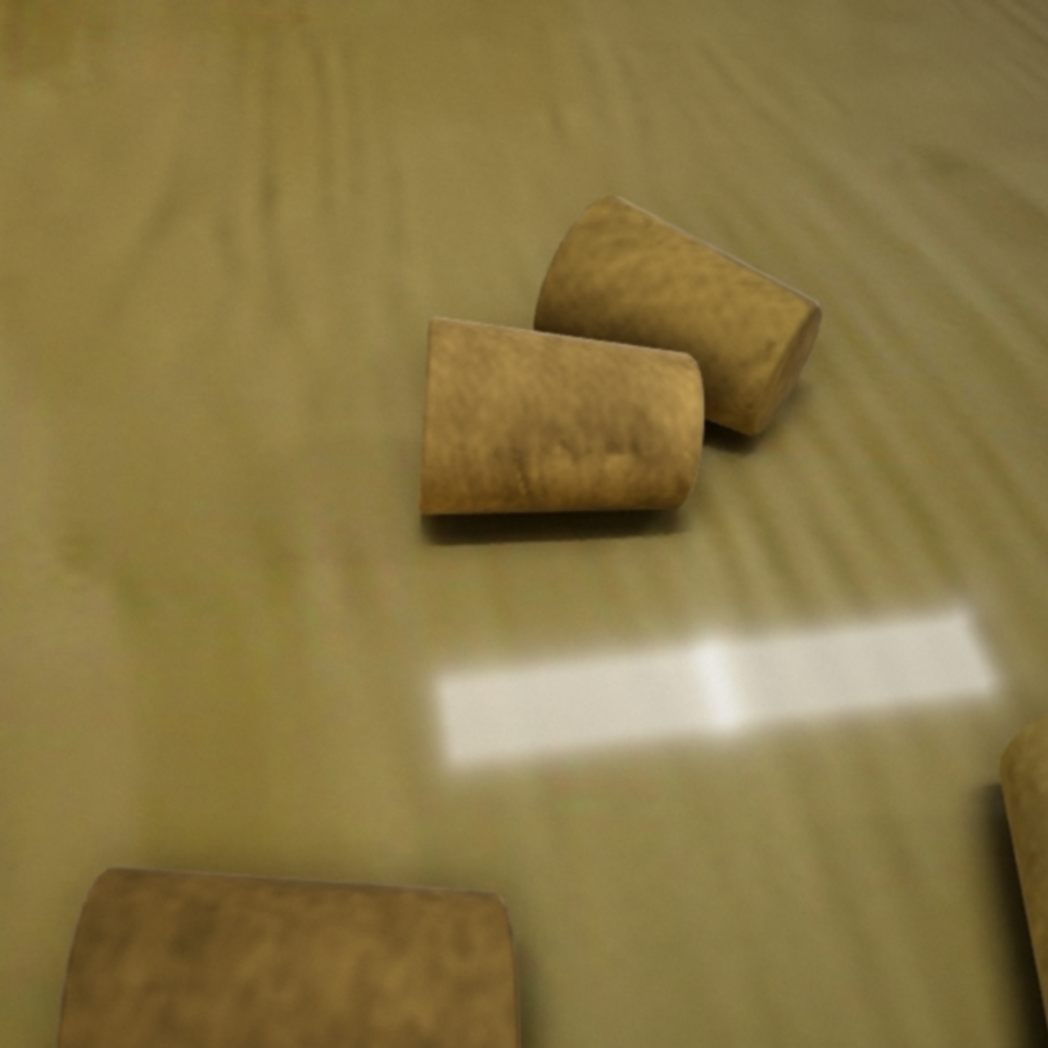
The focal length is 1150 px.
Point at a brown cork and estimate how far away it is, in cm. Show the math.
Location: (578, 402)
Edge pixels: (422, 415), (704, 430)
Span in pixels = sqrt((704 - 422)^2 + (430 - 415)^2) = 282 px
Physical span ≈ 3.0 cm
Depth = focal length * physical span / span in pixels = 1150 * 3.0 / 282 = 12.2 cm
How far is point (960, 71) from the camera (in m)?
0.221
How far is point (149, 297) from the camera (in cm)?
16.8
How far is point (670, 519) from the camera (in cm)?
13.6
